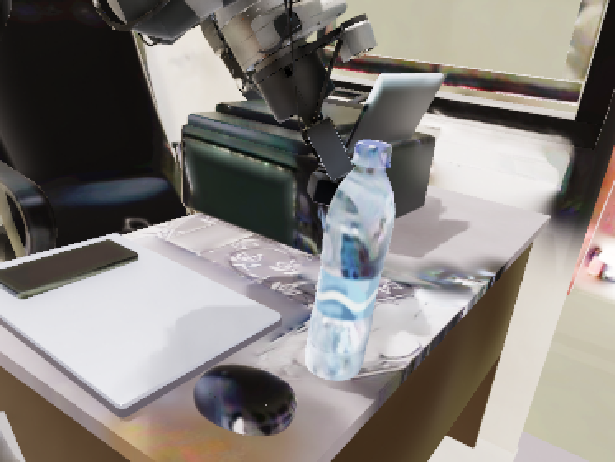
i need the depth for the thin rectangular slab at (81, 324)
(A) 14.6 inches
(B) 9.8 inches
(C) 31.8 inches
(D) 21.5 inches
D
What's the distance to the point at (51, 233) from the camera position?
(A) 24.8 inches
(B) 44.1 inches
B
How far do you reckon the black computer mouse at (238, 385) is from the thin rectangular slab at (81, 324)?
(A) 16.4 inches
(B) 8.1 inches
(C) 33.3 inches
B
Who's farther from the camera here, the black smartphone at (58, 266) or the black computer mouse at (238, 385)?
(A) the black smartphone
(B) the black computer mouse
A
